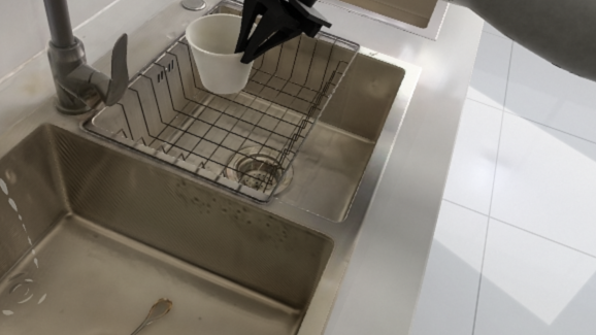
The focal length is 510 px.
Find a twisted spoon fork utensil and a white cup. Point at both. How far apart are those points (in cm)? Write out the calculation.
Twisted spoon fork utensil: pixel (155, 310), depth: about 65.0 cm
White cup: pixel (226, 71), depth: about 62.5 cm
Offset across the image: about 31.4 cm
Depth offset = 65.0 - 62.5 = 2.5 cm
Distance = sqrt(offset across the image^2 + depth offset^2) = sqrt(31.4^2 + 2.5^2) = 31.5 cm
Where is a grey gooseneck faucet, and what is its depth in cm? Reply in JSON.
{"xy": [99, 93], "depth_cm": 60.0}
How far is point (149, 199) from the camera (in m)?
0.655
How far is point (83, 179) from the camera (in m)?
0.680
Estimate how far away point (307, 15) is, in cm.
55.0
